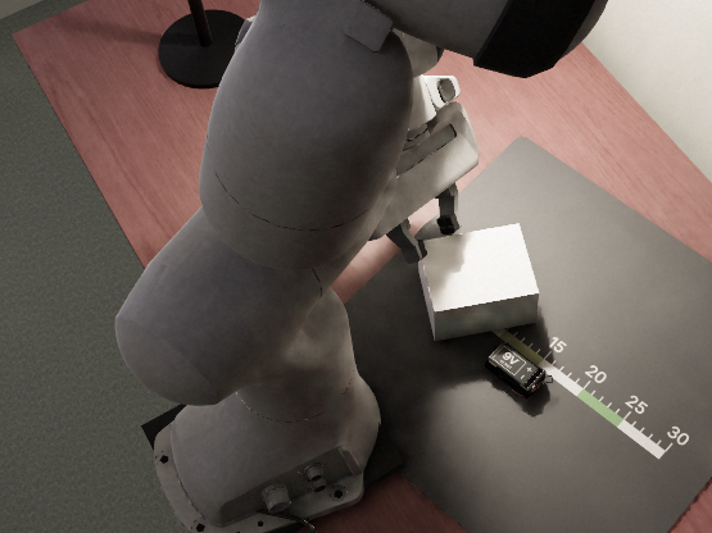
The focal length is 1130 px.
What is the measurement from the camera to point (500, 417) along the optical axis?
1123 millimetres

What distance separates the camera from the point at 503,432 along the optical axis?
1114 millimetres

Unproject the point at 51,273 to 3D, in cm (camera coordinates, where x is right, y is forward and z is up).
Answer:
(-56.7, 213.0, -1.3)

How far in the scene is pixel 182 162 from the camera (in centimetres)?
130.9

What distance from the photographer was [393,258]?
4.010ft

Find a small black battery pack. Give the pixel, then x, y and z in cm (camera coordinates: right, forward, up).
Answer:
(525, 382), at (16.8, 111.8, -11.5)

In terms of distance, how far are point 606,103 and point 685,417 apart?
0.40 m

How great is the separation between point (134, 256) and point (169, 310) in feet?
4.62

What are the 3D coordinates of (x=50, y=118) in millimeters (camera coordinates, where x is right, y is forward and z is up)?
(-620, 2317, 301)

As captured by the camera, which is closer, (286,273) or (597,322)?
(286,273)

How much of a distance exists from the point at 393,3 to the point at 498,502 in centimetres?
64.6

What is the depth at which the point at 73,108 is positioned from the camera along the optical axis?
4.462 ft

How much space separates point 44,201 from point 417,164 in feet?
4.34

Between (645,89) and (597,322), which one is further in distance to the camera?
(645,89)

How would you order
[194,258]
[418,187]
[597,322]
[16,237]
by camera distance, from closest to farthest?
[194,258], [418,187], [597,322], [16,237]

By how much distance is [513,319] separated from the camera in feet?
3.80

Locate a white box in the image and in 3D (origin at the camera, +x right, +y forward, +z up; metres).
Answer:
(502, 281), at (0.146, 1.129, -0.015)

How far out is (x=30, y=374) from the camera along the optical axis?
79.79 inches

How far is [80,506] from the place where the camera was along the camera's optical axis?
1897mm
